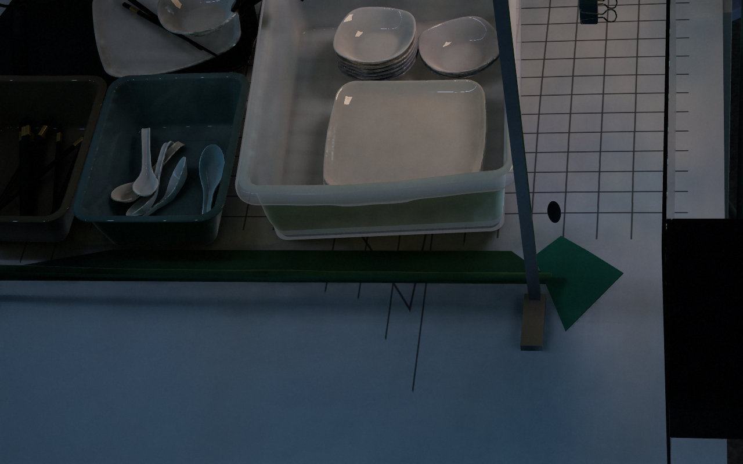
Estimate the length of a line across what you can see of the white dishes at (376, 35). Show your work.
Actual size ≈ 12.8 cm
Edge pixels: (334, 35), (414, 35)
Size in the image = 414 - 334 = 80 px
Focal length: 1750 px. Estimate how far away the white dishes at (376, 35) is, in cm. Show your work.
Distance from the camera = focal length × actual size / size in the image = 1750 × 12.8 / 80 = 280.0 cm
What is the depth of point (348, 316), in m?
2.485
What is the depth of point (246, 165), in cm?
249.0
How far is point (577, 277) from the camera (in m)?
2.469
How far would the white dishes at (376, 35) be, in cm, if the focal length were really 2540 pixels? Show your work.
Distance from the camera = focal length × actual size / size in the image = 2540 × 12.8 / 80 = 406.4 cm
